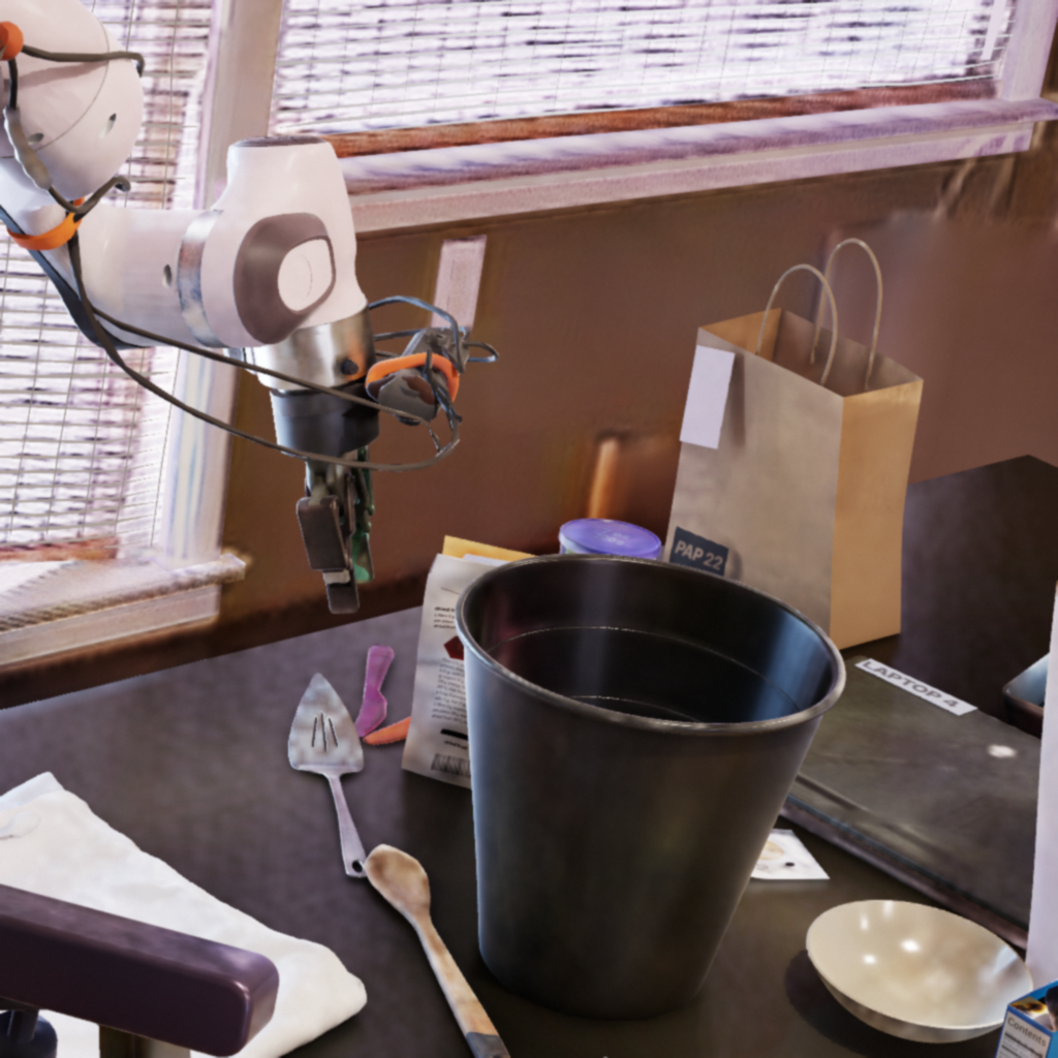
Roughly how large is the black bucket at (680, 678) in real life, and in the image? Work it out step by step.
Physical span ≈ 34.0 cm
Opposite edges: (643, 558), (677, 1009)
Span in the image = √((677 − 643)² + (1009 − 558)²) = 452 px
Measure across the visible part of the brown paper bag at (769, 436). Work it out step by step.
Physical span ≈ 22.4 cm
Opposite edges: (682, 428), (912, 450)
Span in the image = √((912 − 682)² + (450 − 428)²) = 231 px
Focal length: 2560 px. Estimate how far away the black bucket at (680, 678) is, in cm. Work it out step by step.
Distance from the camera = focal length × physical span / span in the image = 2560 × 34.0 / 452 = 192.6 cm
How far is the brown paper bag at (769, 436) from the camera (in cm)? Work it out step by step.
Distance from the camera = focal length × physical span / span in the image = 2560 × 22.4 / 231 = 248.2 cm
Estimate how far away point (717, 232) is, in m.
3.45
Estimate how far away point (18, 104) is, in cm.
147.6
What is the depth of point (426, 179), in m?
2.97
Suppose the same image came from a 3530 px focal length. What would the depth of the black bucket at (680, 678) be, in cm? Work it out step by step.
Distance from the camera = focal length × physical span / span in the image = 3530 × 34.0 / 452 = 265.5 cm
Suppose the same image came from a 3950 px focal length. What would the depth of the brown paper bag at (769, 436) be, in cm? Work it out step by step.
Distance from the camera = focal length × physical span / span in the image = 3950 × 22.4 / 231 = 383.0 cm
